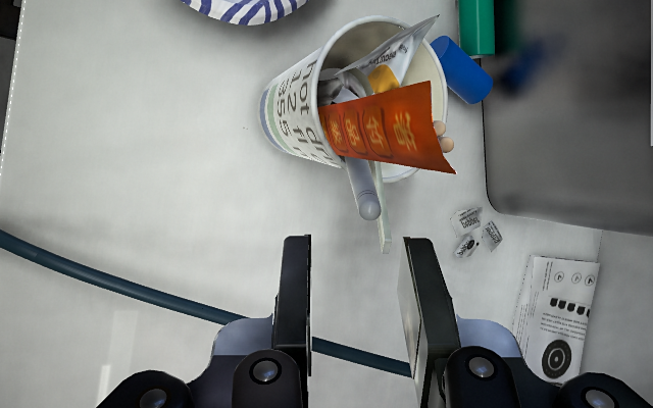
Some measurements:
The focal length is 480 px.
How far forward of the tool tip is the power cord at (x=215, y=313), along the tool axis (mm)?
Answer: 97 mm.
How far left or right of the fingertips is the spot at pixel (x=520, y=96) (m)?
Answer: Right by 0.157 m.
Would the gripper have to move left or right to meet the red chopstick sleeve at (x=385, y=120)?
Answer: Right.
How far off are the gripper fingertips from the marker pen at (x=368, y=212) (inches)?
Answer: 2.2 in.
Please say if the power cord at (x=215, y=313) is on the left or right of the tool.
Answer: Left.
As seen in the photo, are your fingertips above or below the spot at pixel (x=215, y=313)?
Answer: Above.
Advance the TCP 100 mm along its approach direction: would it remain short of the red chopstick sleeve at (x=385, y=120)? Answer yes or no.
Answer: No.
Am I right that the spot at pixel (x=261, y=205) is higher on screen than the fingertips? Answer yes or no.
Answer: Yes.
